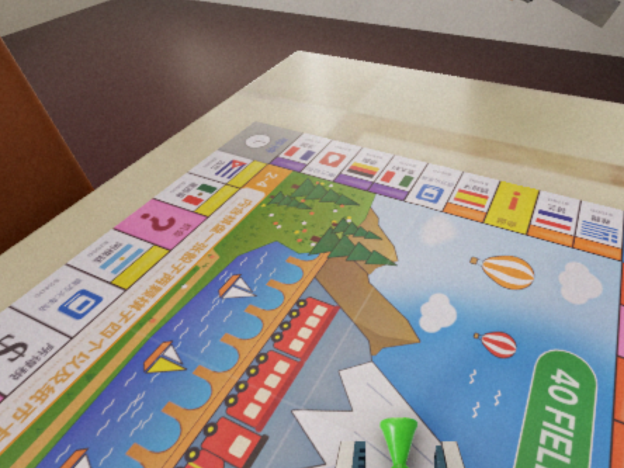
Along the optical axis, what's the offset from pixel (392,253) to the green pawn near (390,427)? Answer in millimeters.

-92 millimeters

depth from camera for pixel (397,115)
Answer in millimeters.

400 millimeters

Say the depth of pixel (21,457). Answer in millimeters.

212 millimeters

